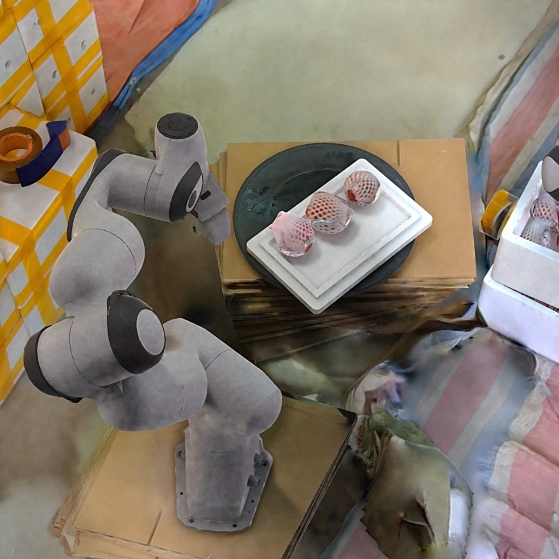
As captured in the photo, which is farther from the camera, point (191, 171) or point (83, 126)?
point (83, 126)

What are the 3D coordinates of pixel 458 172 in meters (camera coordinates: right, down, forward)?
(0.388, -0.233, 2.620)

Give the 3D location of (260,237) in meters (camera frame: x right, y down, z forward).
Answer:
(-0.040, -0.087, 2.483)

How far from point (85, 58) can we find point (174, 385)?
1.182m

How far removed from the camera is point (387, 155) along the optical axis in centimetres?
264.6

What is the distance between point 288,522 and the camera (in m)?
2.244

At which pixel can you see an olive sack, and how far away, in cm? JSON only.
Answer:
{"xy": [432, 524], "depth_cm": 229.2}

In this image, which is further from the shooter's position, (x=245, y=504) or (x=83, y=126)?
(x=83, y=126)

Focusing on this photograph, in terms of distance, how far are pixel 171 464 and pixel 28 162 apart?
651 mm

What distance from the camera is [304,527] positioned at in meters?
2.270

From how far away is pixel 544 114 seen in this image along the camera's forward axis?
2919 mm

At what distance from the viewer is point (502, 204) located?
105.05 inches

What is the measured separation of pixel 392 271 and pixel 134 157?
667 millimetres

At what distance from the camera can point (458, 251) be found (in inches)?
98.88

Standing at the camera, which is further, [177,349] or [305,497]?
[305,497]

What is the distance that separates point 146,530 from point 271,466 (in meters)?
0.262

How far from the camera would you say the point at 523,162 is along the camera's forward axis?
111.50 inches

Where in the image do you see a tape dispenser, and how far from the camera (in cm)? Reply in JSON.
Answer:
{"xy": [46, 156], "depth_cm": 238.0}

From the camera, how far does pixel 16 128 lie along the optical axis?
2.412 metres
